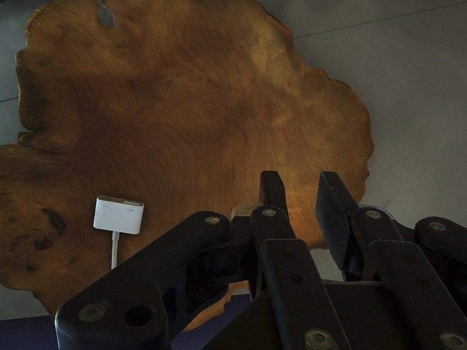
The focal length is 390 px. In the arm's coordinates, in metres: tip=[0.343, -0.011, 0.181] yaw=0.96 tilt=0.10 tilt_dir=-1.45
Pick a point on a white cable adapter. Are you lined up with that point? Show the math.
White cable adapter: at (114, 212)
Going straight down, the gripper lands at: (286, 117)
Error right in the image ~ -0.129 m
Error up in the image ~ -0.093 m
Image right, in the arm's axes = (cos(yaw), sin(yaw)) = (cos(0.96), sin(0.96)) = (0.574, 0.819)
Image up, in the arm's axes = (-sin(yaw), cos(yaw)) = (-0.819, 0.574)
Move = error right * image right + error up * image up = -0.129 * (0.574, 0.819) + (-0.093) * (-0.819, 0.574) = (0.002, -0.159) m
Goal = tip + move = (0.343, -0.011) + (0.002, -0.159) = (0.345, -0.170) m
Length of the move = sqrt(0.002**2 + (-0.159)**2) = 0.159 m
Lined up (within 0.02 m)? 0.159 >= 0.02, so no
